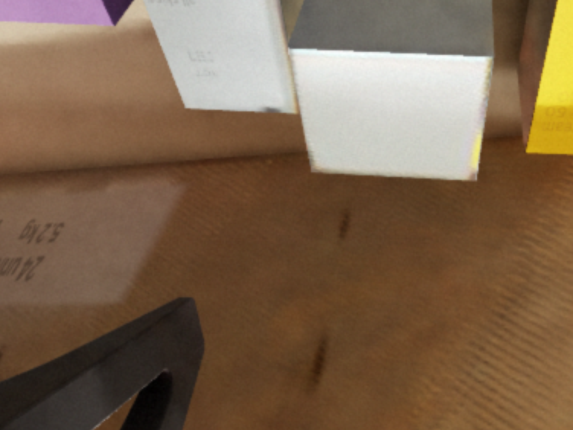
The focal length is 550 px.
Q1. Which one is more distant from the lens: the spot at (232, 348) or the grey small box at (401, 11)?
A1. spot at (232, 348)

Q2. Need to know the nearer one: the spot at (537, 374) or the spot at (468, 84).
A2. spot at (468, 84)

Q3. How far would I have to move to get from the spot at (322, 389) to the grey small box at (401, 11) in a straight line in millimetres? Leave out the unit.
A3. 150

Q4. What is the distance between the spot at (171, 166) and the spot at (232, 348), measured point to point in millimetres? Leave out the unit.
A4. 146

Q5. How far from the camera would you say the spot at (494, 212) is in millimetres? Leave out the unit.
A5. 255

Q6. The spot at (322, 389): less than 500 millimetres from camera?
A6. yep

